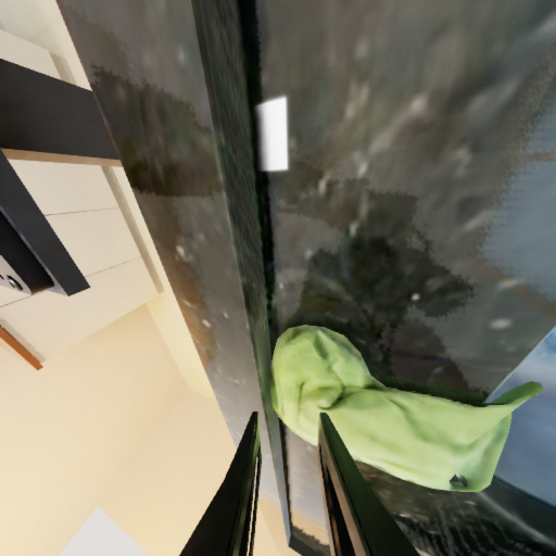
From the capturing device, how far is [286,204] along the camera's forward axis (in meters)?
0.066

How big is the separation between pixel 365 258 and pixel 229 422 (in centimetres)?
17.9

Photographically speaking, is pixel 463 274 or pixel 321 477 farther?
pixel 321 477

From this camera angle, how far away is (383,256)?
0.062 m

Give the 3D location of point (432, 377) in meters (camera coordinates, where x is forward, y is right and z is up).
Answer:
(0.078, 0.071, -0.045)

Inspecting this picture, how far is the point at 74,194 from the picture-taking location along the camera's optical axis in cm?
108.5

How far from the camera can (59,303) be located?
1.079 meters

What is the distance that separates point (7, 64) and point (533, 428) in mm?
453

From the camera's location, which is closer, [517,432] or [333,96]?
[333,96]

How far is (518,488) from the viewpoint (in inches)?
4.84

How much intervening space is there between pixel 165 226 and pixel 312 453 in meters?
0.221

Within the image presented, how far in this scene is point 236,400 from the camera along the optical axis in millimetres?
125

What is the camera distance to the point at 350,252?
66 millimetres

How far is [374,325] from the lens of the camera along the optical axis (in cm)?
7.7

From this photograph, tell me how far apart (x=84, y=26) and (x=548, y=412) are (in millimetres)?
378

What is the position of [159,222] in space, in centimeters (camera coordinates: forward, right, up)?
(7.0, -4.9, 2.3)

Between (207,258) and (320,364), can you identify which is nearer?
(207,258)
